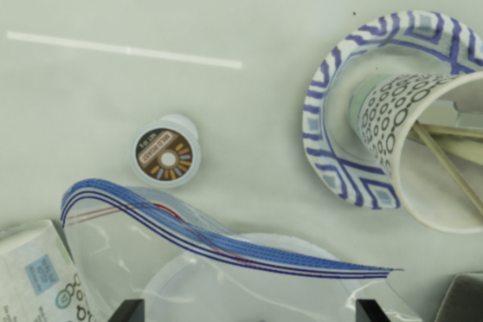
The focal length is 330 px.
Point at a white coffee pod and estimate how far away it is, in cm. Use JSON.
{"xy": [152, 144], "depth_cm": 22.6}
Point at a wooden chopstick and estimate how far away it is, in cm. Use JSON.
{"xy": [477, 201], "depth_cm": 18.0}
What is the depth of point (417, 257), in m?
0.322
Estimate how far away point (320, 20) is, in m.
0.254
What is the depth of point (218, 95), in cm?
26.6
